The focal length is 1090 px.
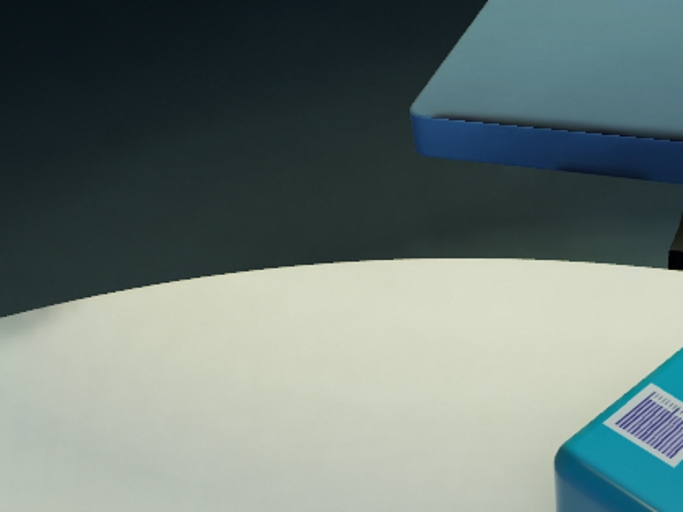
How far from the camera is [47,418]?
0.398m

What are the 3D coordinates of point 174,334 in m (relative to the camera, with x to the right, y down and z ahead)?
(-0.065, 0.030, 0.425)

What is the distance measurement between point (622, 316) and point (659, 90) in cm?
18.1

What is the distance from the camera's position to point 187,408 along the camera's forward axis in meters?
0.390

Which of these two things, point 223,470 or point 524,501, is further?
point 223,470

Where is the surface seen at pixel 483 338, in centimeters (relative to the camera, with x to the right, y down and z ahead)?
(5.2, 3.0, 39.5)

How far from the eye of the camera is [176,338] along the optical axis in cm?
42.3

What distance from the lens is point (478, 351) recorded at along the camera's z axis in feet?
1.280

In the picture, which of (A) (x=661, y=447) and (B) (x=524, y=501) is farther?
(B) (x=524, y=501)

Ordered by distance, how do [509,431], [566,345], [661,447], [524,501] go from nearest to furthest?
1. [661,447]
2. [524,501]
3. [509,431]
4. [566,345]

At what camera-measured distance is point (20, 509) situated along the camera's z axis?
0.364 meters

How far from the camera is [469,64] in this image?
58.3cm

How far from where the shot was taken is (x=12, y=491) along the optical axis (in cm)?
37.1

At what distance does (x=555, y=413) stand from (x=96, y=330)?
185 mm

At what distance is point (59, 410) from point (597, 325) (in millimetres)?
198

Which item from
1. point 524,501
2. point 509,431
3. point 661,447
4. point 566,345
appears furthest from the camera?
point 566,345

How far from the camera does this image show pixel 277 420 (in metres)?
0.378

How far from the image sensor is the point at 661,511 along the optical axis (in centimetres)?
27.1

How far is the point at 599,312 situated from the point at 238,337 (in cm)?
13.6

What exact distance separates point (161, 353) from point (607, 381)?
167 mm

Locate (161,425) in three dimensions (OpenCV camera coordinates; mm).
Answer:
(-63, 60, 385)

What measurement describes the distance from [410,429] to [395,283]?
0.080m

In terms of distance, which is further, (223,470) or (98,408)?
(98,408)
